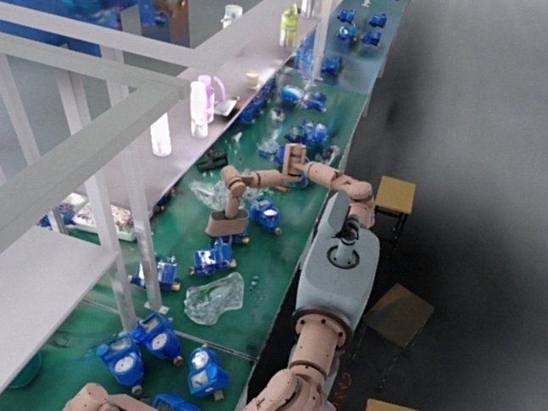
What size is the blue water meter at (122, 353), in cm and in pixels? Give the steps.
Physical size ≈ 16.7 cm
Edges: (111, 339), (142, 380)
Apparent size = √((142 − 111)² + (380 − 339)²) = 51 px
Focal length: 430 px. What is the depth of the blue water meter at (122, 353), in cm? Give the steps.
Distance = focal length × physical size ÷ apparent size = 430 × 16.7 ÷ 51 = 140.8 cm
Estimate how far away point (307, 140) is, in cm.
260.8
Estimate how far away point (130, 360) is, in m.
1.389
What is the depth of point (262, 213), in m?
1.977
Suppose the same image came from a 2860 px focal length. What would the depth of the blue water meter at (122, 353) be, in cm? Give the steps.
Distance = focal length × physical size ÷ apparent size = 2860 × 16.7 ÷ 51 = 936.5 cm
